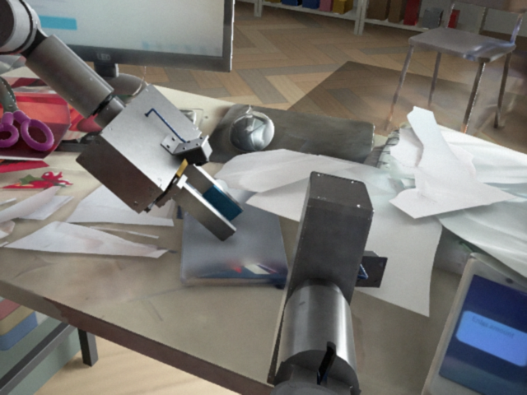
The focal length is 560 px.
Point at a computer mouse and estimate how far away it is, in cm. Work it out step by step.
Pixel: (247, 127)
Endpoints: (229, 128), (273, 135)
Size in the image = √((273 - 229)² + (135 - 128)²) = 45 px
True size ≈ 6.7 cm
Depth = focal length × true size / size in the image = 560 × 6.7 / 45 = 83.4 cm
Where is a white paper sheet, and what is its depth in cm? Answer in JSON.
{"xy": [286, 164], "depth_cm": 71.8}
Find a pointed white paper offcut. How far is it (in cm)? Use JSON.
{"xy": [95, 239], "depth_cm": 62.9}
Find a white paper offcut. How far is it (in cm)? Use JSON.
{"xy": [431, 151], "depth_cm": 76.9}
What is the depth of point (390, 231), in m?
0.557
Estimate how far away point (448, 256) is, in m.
0.616
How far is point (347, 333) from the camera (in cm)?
31.3
